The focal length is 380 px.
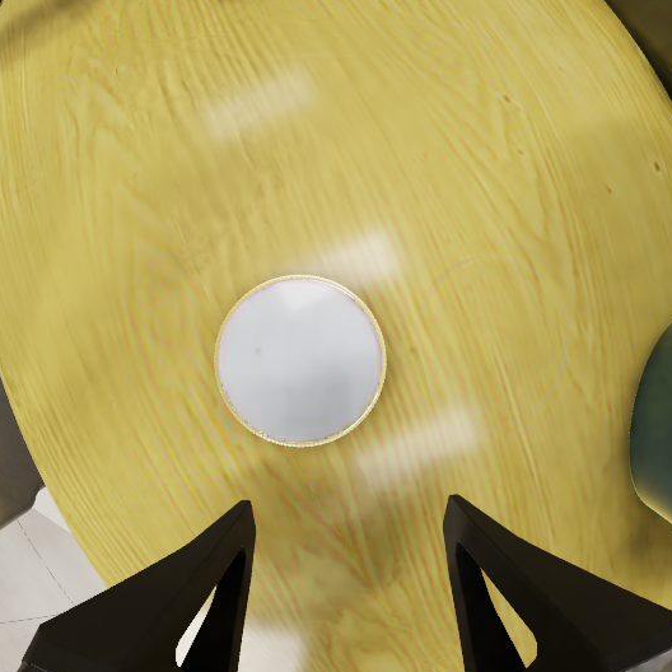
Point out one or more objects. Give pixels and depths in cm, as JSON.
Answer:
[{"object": "round jar lid", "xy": [294, 371], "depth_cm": 18.5}]

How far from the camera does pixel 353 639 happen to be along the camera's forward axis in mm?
201

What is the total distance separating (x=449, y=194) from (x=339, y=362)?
0.114m

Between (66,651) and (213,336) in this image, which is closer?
(66,651)

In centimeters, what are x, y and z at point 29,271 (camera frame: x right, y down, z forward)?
(-20.4, -5.1, 19.2)

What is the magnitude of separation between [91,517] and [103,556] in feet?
0.106

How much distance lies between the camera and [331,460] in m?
0.198

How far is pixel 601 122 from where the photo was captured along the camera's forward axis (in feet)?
0.654

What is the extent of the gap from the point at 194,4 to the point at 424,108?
0.193 meters

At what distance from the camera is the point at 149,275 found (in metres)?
0.195

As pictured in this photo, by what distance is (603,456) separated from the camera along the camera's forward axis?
203mm

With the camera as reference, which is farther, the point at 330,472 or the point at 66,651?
the point at 330,472

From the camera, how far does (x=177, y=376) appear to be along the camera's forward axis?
0.642 ft

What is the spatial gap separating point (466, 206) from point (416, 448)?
140mm

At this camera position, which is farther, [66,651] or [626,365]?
[626,365]

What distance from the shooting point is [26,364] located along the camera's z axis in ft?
0.633

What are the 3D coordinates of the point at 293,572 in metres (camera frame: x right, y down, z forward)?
(-0.027, 0.145, 0.199)

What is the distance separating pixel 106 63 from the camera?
191 mm
